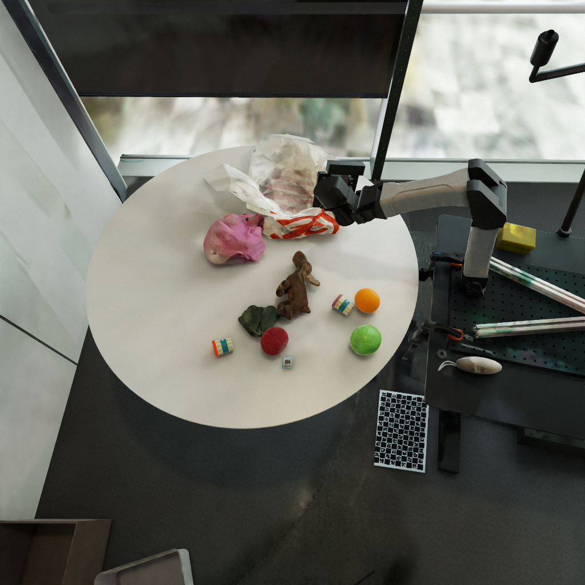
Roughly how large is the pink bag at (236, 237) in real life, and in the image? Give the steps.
Actual size ≈ 17.9 cm
Opposite edges: (204, 239), (262, 237)
Apparent size = √((262 - 204)² + (239 - 237)²) = 58 px
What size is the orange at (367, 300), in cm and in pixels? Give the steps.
Actual size ≈ 7.2 cm
Opposite edges: (357, 290), (376, 309)
Apparent size = √((376 - 357)² + (309 - 290)²) = 27 px
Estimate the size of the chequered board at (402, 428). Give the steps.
Actual size ≈ 31.4 cm
Opposite edges: (399, 468), (405, 393)
Apparent size = √((405 - 399)² + (468 - 393)²) = 75 px
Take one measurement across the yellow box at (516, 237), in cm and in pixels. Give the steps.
Actual size ≈ 7.9 cm
Opposite edges: (513, 252), (519, 225)
Apparent size = √((519 - 513)² + (252 - 225)²) = 28 px
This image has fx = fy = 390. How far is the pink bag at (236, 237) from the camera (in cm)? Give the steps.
Distance from the camera = focal length · actual size / apparent size = 390 · 17.9 / 58 = 120.4 cm
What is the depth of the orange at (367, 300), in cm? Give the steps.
Distance from the camera = focal length · actual size / apparent size = 390 · 7.2 / 27 = 104.0 cm
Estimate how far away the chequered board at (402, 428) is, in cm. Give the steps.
Distance from the camera = focal length · actual size / apparent size = 390 · 31.4 / 75 = 163.3 cm
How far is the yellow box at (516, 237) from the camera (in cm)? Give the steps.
Distance from the camera = focal length · actual size / apparent size = 390 · 7.9 / 28 = 110.0 cm
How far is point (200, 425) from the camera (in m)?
1.711
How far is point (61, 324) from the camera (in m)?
1.738
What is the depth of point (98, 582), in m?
1.331
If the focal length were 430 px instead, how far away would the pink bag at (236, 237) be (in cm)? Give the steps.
Distance from the camera = focal length · actual size / apparent size = 430 · 17.9 / 58 = 132.7 cm
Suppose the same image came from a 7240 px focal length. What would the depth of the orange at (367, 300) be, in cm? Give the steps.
Distance from the camera = focal length · actual size / apparent size = 7240 · 7.2 / 27 = 1930.7 cm
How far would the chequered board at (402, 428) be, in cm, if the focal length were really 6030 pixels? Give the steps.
Distance from the camera = focal length · actual size / apparent size = 6030 · 31.4 / 75 = 2524.6 cm
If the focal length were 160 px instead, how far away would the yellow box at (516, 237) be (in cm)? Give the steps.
Distance from the camera = focal length · actual size / apparent size = 160 · 7.9 / 28 = 45.1 cm
